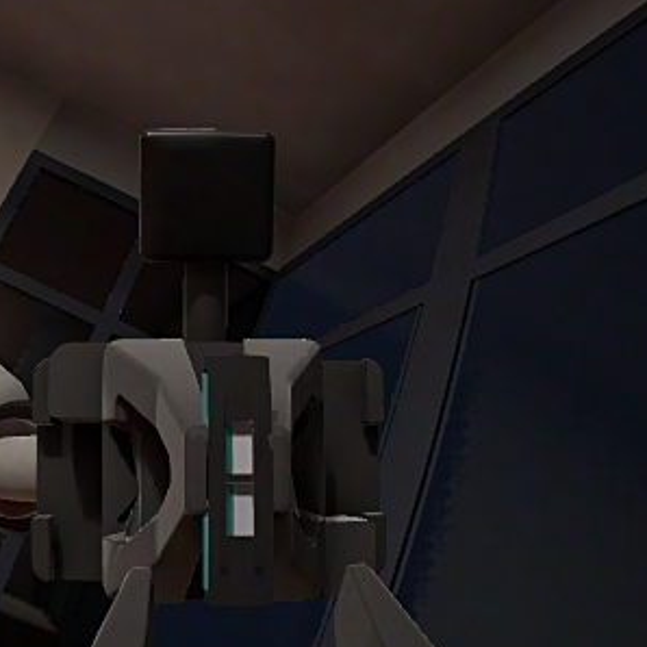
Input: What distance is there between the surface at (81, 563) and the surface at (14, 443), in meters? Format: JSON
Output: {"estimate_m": 0.112}
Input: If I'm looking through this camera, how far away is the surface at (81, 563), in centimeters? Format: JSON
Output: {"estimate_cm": 18.9}
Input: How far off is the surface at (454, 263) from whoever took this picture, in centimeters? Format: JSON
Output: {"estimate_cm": 155.7}
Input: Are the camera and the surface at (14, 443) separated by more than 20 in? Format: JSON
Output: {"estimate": false}
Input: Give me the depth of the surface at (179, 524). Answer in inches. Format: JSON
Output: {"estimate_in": 4.5}
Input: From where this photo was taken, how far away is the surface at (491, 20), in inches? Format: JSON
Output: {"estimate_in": 70.3}
